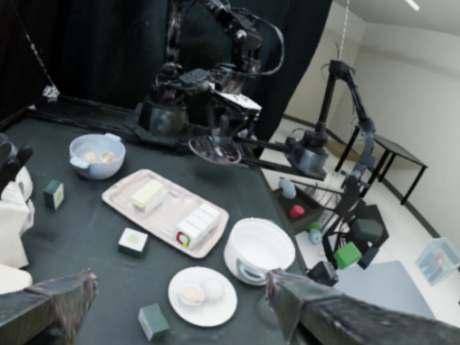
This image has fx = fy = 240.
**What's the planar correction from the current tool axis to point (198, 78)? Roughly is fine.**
In the tool frame, pointing the fingers straight at point (198, 78) calls for a shift of 1 cm right and 9 cm up.

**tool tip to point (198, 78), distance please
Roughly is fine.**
It measures 36 cm.

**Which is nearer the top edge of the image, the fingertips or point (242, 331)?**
The fingertips are closer to the top edge than point (242, 331).

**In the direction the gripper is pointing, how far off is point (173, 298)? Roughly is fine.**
About 16 cm.

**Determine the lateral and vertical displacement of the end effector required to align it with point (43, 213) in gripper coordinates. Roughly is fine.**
Move the gripper 25 cm left and 12 cm down.

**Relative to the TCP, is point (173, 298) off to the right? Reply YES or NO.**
NO.

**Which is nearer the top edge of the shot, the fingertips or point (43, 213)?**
Point (43, 213) is nearer the top of the shot than the fingertips.

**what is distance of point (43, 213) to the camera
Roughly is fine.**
Around 34 cm.

